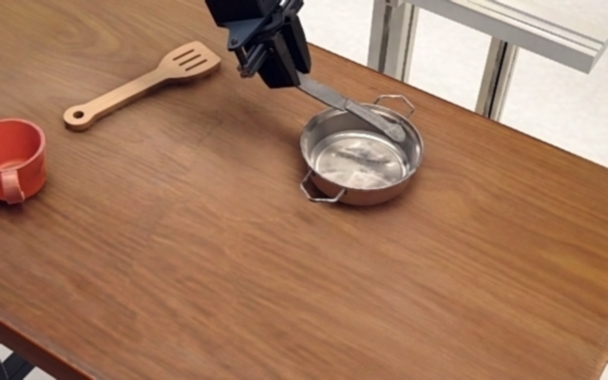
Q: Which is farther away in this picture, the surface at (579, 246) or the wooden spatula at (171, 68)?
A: the wooden spatula at (171, 68)
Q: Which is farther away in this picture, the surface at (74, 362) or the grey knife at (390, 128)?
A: the grey knife at (390, 128)
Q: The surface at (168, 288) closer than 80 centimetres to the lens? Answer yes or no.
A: yes
